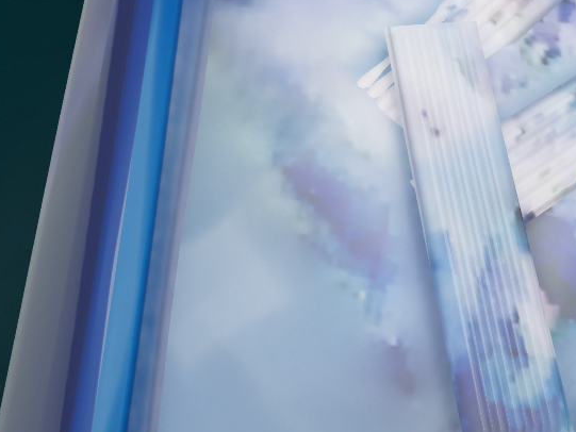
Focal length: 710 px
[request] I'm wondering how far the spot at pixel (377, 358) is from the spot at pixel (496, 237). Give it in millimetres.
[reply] approx. 83 mm
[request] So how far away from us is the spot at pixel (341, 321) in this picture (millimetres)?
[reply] approx. 348 mm
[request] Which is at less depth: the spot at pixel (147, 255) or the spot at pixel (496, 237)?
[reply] the spot at pixel (147, 255)
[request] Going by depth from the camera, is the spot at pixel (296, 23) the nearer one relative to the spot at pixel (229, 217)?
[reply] no
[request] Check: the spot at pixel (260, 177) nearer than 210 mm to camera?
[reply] no
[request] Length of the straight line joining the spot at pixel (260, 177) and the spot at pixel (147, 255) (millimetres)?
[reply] approx. 118 mm
